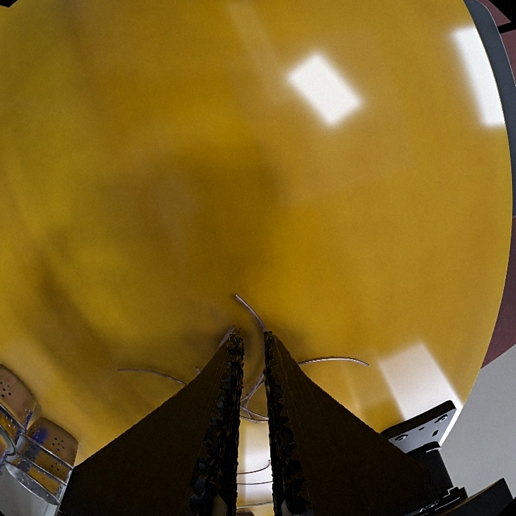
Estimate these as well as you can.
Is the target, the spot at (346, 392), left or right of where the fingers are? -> Right
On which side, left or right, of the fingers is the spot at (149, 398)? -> Left
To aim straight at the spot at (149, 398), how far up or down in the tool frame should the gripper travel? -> 57mm down
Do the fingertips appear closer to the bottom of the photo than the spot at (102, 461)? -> No
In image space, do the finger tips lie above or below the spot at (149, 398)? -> Above
